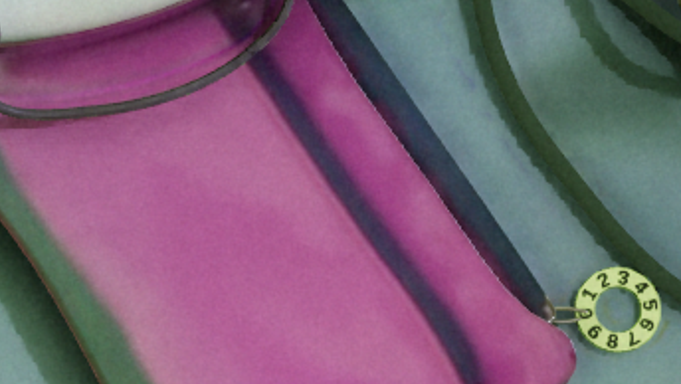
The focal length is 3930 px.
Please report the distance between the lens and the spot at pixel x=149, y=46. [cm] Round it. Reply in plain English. Maybe 101 cm.
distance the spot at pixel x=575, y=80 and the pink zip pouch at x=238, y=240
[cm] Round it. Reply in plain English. I get 10 cm.
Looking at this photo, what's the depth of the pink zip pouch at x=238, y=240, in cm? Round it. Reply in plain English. It's roughly 100 cm from the lens.
